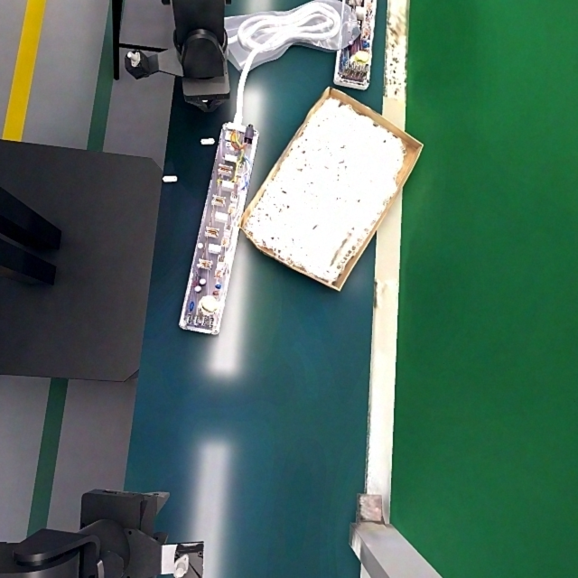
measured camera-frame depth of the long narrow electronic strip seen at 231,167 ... 27.3 inches
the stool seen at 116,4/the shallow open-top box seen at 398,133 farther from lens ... the stool
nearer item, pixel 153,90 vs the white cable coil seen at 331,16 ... the white cable coil seen at 331,16
